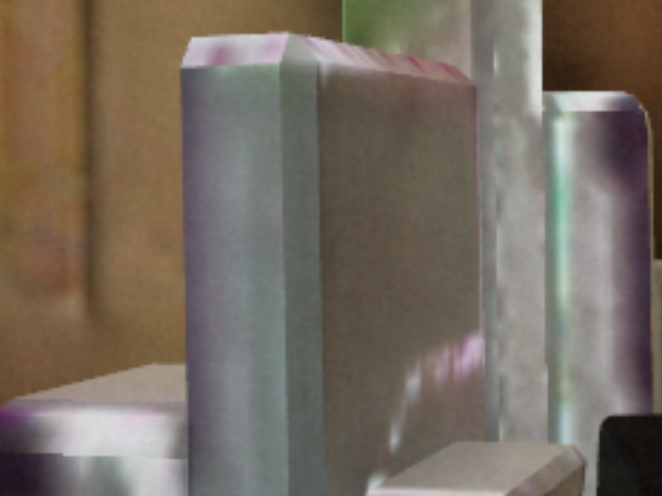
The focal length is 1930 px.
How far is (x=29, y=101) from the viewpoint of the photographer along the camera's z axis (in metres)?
0.14

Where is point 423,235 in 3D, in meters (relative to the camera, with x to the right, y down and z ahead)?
(0.003, 0.000, 0.072)

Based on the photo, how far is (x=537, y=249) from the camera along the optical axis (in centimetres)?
12.0

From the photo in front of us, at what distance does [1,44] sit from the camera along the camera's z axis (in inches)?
5.53

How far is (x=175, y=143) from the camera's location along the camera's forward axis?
141 mm

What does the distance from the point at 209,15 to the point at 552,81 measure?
2.6 cm

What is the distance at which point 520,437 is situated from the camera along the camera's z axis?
0.12 m

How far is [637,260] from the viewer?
12.6cm

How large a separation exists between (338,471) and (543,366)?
0.198 ft

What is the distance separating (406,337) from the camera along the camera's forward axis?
70mm

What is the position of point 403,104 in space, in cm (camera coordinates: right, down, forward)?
(0.3, -0.5, 7.0)

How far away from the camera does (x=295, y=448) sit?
0.06 metres

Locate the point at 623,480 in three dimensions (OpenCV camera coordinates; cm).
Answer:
(0.9, 0.7, 6.0)

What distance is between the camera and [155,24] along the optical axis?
5.55 inches
